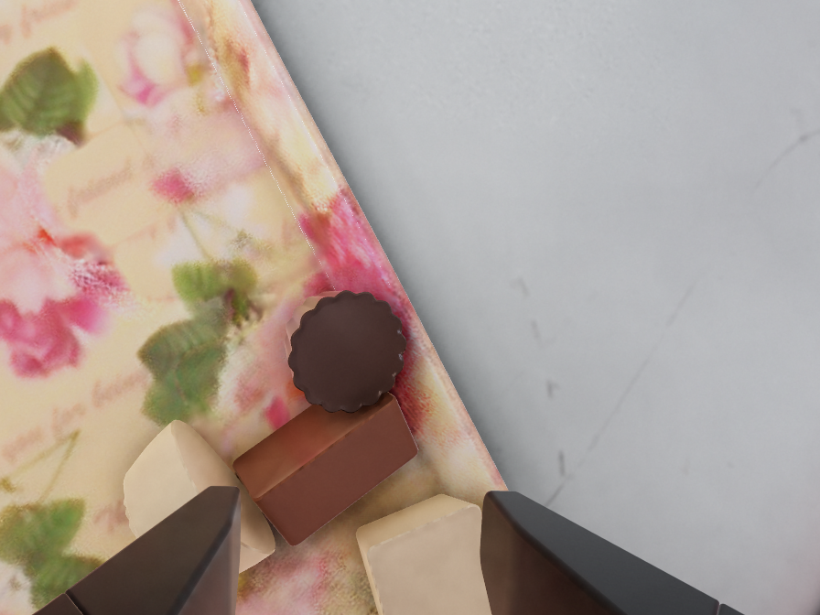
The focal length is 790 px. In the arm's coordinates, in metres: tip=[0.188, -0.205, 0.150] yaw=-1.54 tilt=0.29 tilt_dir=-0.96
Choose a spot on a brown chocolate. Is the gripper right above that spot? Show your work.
Brown chocolate: pixel (367, 447)
Spot straight below the gripper: (253, 406)
Gap right in the image ~ 0.020 m
Gap up in the image ~ -0.005 m
Image right, in the arm's axes = (cos(yaw), sin(yaw)) = (cos(-1.54), sin(-1.54)) = (0.031, -1.000)
Image up, in the arm's axes = (-sin(yaw), cos(yaw)) = (1.000, 0.031)
Move = gap right * image right + gap up * image up = 0.020 * (0.031, -1.000) + (-0.005) * (1.000, 0.031) = (-0.004, -0.020) m
New position = tip + move = (0.188, -0.205) + (-0.004, -0.020) = (0.184, -0.225) m
Length of the move = sqrt((-0.004)**2 + (-0.020)**2) = 0.02040 m
Lined up (within 0.02 m)? 0.02040 >= 0.02, so no
